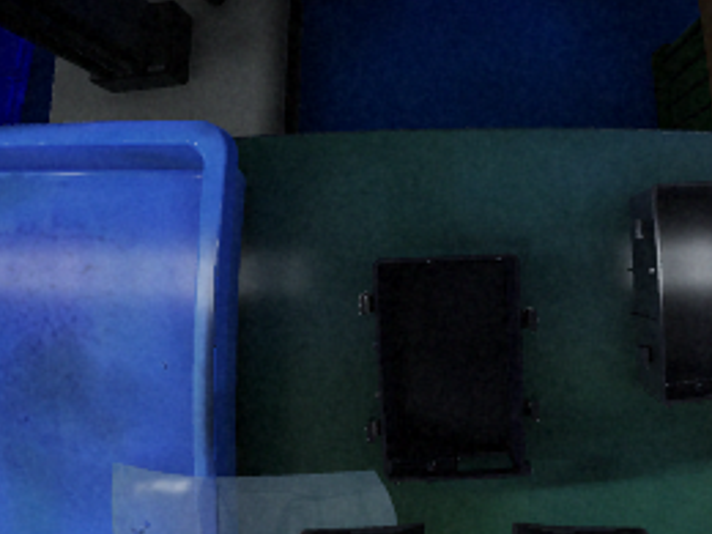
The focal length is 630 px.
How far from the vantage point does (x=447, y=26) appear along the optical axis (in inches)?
44.54

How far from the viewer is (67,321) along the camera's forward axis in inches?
16.53

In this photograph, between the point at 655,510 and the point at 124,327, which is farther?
the point at 124,327

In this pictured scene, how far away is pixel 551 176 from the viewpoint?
0.372 m

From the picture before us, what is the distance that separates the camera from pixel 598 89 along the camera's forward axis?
1.085 m

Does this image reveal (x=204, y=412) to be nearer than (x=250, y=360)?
Yes

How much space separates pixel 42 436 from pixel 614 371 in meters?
0.412

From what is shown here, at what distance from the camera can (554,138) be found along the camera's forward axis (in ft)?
1.217

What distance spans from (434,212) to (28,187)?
300 mm

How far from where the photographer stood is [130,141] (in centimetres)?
34.0

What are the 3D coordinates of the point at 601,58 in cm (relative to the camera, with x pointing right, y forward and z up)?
(46.0, 108.3, 40.2)

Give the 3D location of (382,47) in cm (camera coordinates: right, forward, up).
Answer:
(4.2, 115.2, 42.0)

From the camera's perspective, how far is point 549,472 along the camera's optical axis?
37.3cm

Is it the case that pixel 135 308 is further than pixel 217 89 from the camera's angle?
No

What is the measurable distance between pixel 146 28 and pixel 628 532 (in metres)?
0.984

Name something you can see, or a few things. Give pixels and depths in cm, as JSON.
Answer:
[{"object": "housing", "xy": [683, 267], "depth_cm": 35.6}, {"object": "black open-top container", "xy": [461, 305], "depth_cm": 37.9}]

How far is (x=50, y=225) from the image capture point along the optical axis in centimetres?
42.2

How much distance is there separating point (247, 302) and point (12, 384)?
0.209 m
